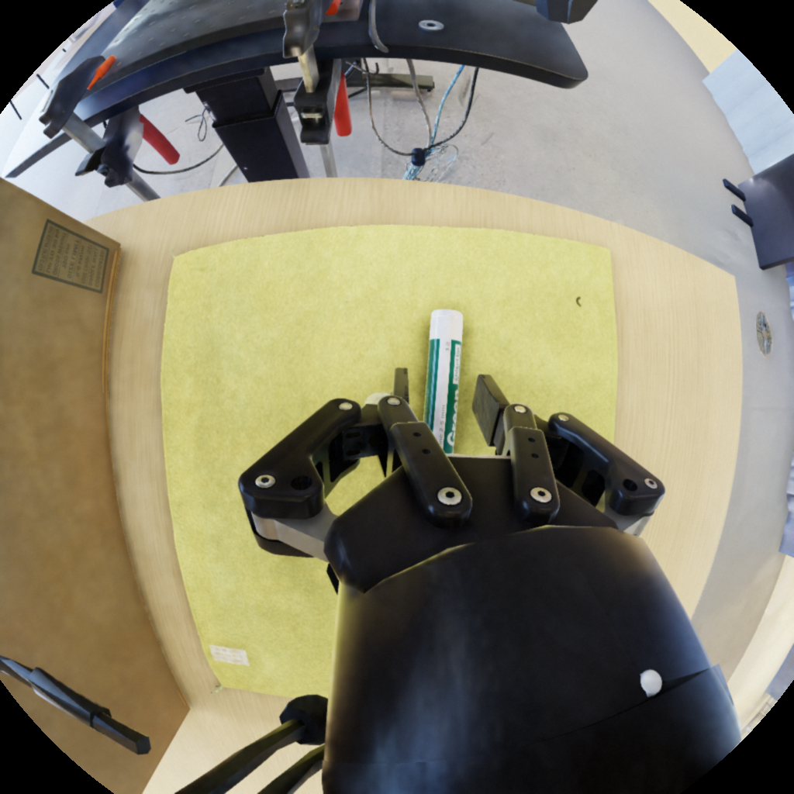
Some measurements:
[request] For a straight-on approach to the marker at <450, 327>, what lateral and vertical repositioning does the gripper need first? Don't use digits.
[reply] Right six millimetres, up twenty-nine millimetres.
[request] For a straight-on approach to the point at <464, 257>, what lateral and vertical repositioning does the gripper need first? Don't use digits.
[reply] Right nineteen millimetres, up sixty-five millimetres.
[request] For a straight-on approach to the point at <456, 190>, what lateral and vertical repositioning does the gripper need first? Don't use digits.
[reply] Right eighteen millimetres, up one hundred twelve millimetres.
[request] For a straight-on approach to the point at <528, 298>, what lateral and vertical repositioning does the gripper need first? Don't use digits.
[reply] Right sixty millimetres, up forty-two millimetres.
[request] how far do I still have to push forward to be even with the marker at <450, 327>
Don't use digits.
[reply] Fifteen millimetres.
